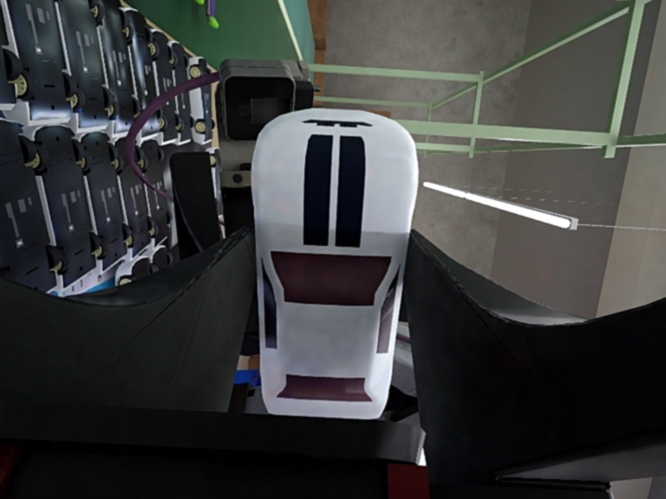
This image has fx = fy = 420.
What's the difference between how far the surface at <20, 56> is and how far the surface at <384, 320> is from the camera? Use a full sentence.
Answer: How much farther the surface at <20, 56> is than the surface at <384, 320> from the camera: 0.126 meters.
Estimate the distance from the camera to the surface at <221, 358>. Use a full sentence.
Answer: The estimated depth of the surface at <221, 358> from the camera is 0.114 meters.
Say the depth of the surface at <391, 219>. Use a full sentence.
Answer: The z-distance from the camera to the surface at <391, 219> is 0.135 meters.
